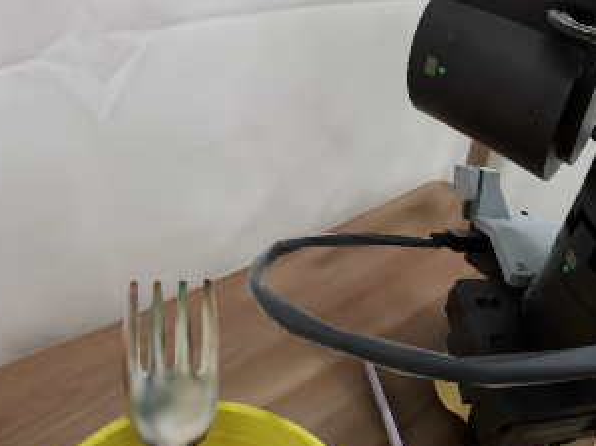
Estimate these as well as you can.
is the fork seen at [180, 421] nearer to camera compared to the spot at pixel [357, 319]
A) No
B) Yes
B
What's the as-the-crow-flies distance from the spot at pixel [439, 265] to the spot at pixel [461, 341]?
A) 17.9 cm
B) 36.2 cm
A
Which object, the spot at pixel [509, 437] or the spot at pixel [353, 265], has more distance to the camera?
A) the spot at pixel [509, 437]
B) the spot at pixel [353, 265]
B
